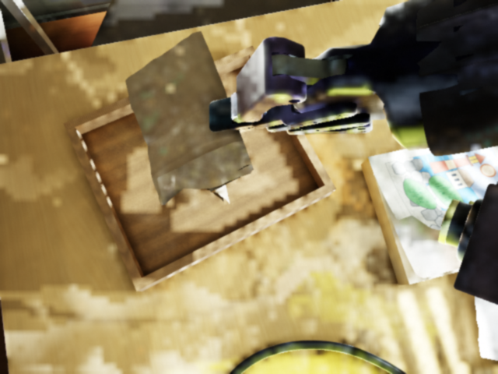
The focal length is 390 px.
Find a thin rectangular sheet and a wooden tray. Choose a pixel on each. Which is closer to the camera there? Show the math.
Thin rectangular sheet: pixel (165, 117), depth ≈ 29.6 cm
Wooden tray: pixel (324, 192), depth ≈ 36.1 cm
Comparison: 29.6 < 36.1
Closer: thin rectangular sheet
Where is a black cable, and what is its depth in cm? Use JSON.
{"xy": [309, 344], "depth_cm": 34.1}
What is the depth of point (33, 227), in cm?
35.8
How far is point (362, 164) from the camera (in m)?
0.39
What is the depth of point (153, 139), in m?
0.30
